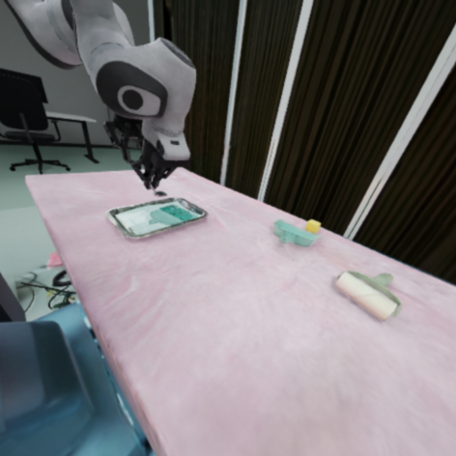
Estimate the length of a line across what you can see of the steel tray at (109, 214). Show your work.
Actual size ~ 26.0 cm
Edge pixels: (114, 225), (202, 209)
Apparent size = sqrt((202 - 114)**2 + (225 - 209)**2) = 89 px
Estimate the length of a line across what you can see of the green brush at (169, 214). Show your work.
Actual size ~ 13.0 cm
Edge pixels: (148, 221), (186, 210)
Apparent size = sqrt((186 - 148)**2 + (221 - 210)**2) = 40 px
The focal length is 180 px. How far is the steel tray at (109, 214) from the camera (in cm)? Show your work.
Depth = focal length * actual size / apparent size = 180 * 26.0 / 89 = 52.6 cm
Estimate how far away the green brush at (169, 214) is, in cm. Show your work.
Depth = focal length * actual size / apparent size = 180 * 13.0 / 40 = 58.5 cm
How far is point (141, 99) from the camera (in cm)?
32.0
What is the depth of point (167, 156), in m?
0.41
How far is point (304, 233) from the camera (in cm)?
62.4
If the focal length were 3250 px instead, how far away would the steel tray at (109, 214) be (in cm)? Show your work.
Depth = focal length * actual size / apparent size = 3250 * 26.0 / 89 = 949.4 cm
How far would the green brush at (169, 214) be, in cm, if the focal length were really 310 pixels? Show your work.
Depth = focal length * actual size / apparent size = 310 * 13.0 / 40 = 100.8 cm
